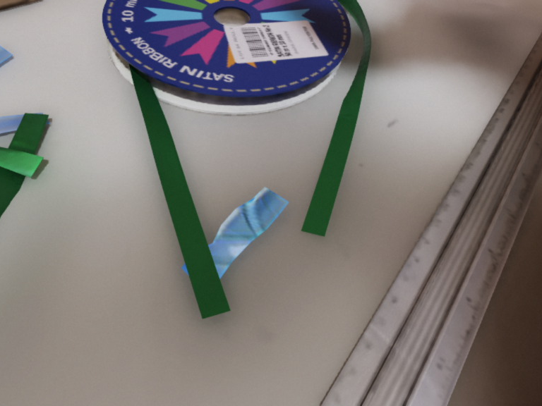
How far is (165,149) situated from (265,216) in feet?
0.163

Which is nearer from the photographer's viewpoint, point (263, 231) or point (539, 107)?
point (263, 231)

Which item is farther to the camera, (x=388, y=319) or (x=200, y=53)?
(x=200, y=53)

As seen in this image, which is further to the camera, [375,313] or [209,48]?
[209,48]

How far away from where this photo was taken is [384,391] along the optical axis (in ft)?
0.418

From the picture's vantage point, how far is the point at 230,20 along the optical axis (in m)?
0.233

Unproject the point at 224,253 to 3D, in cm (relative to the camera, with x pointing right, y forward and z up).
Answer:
(-1.6, 15.2, -1.8)

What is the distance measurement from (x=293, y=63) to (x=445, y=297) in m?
0.124

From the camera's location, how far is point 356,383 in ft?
0.424

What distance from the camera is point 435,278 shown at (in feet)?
0.496

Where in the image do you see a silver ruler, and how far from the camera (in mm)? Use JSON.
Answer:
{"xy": [448, 316], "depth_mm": 142}

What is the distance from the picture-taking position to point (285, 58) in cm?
20.3

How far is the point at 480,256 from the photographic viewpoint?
0.521 feet

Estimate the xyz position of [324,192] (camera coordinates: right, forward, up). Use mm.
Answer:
(22, 173, 4)

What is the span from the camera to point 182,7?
22.1 cm

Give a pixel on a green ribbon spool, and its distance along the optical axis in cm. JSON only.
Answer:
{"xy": [173, 35], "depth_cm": 20.6}

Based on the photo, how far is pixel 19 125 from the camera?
179 mm

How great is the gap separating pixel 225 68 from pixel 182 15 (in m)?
0.046
